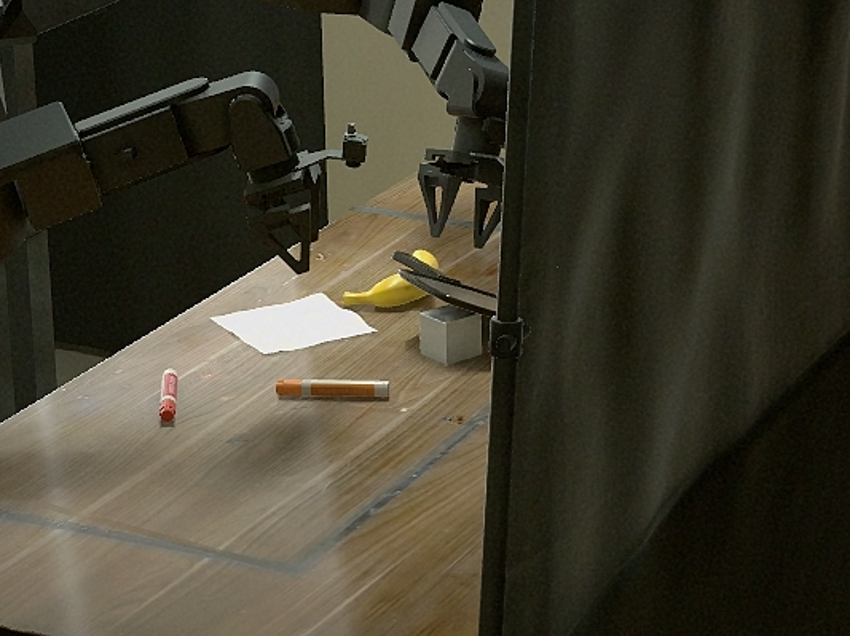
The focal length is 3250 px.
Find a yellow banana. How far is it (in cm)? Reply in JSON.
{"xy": [386, 297], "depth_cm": 384.2}
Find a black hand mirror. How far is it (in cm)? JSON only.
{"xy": [423, 271], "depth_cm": 382.9}
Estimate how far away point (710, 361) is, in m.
3.335
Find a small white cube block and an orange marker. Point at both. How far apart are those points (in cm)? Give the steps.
Small white cube block: pixel (456, 338), depth ≈ 366.7 cm
Orange marker: pixel (351, 388), depth ≈ 357.4 cm
Difference across the image ≈ 13.1 cm
Depth difference = 366.7 - 357.4 = 9.3 cm
Distance = sqrt(difference across the image^2 + depth difference^2) = sqrt(13.1^2 + 9.3^2) = 16.1 cm
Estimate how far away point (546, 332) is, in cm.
286.4
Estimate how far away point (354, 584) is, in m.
3.117
